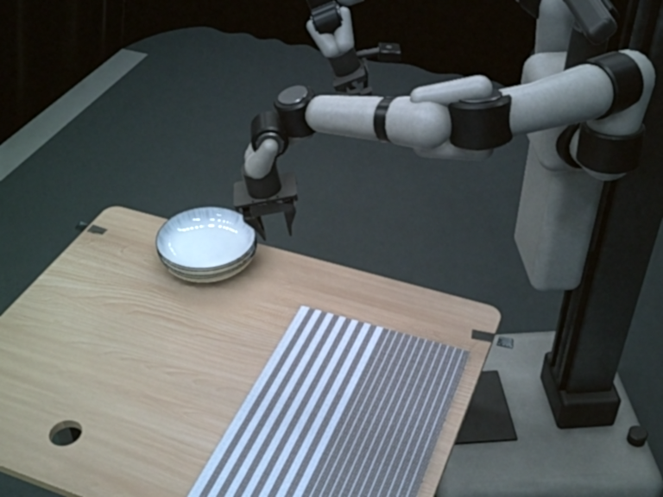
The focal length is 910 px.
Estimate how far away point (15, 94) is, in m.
3.097
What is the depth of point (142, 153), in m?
3.128
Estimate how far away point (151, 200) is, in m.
2.922
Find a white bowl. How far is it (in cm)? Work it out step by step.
Position in the image: (193, 229)
Edges: (156, 239), (254, 239)
Size in the image = 254 − 156 = 98 px
Real size ≈ 17.9 cm
Distance from the camera = focal length × real size / size in the image = 910 × 17.9 / 98 = 166.2 cm
